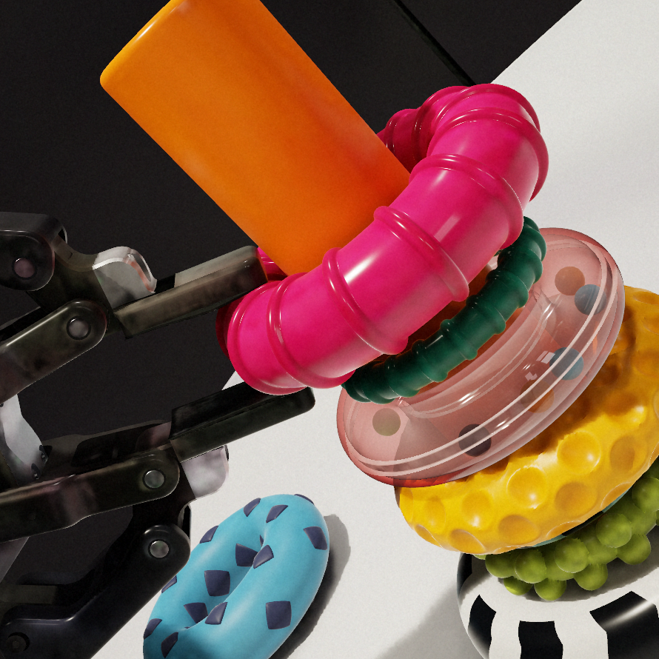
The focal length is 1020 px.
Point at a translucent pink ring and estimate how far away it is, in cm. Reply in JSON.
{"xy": [504, 383], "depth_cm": 22.4}
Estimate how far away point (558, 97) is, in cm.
67.3
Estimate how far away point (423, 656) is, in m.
0.323
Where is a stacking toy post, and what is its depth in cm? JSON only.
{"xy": [241, 95], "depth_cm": 22.3}
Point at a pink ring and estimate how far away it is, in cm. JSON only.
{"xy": [329, 315], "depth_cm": 21.4}
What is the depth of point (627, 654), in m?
0.233
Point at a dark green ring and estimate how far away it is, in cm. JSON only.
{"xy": [451, 344], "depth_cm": 23.1}
